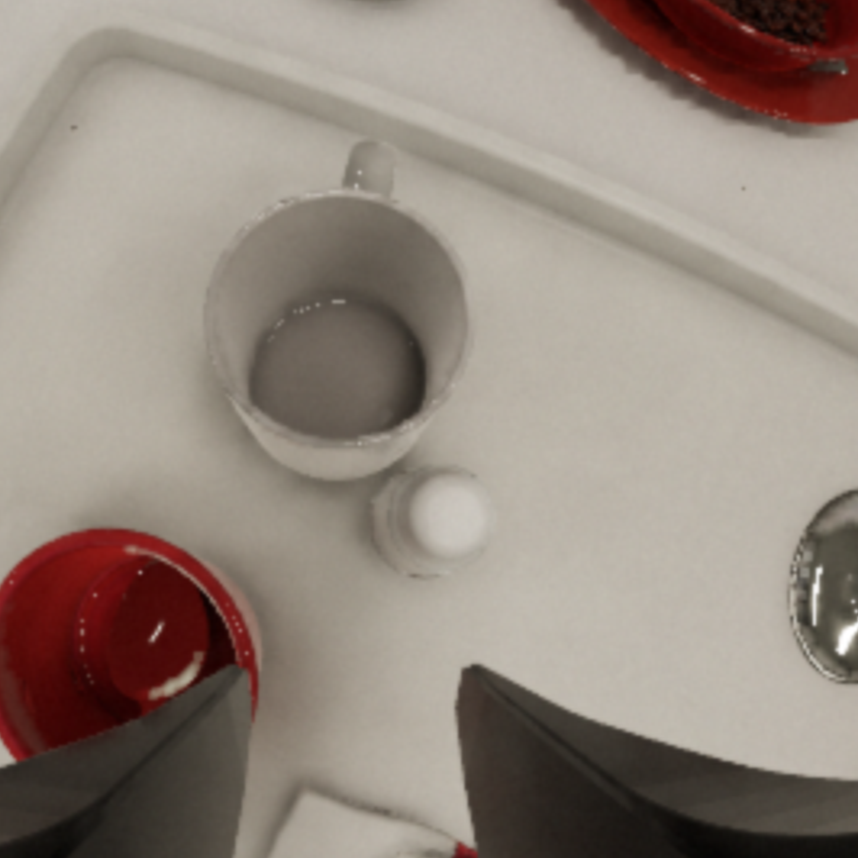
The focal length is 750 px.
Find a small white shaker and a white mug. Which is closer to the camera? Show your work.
Small white shaker: at (443, 537), depth ≈ 22.8 cm
White mug: at (353, 330), depth ≈ 31.0 cm
Comparison: 22.8 < 31.0
Answer: small white shaker
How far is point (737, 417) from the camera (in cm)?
31.0
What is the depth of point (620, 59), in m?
0.36
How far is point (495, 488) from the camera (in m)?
0.30
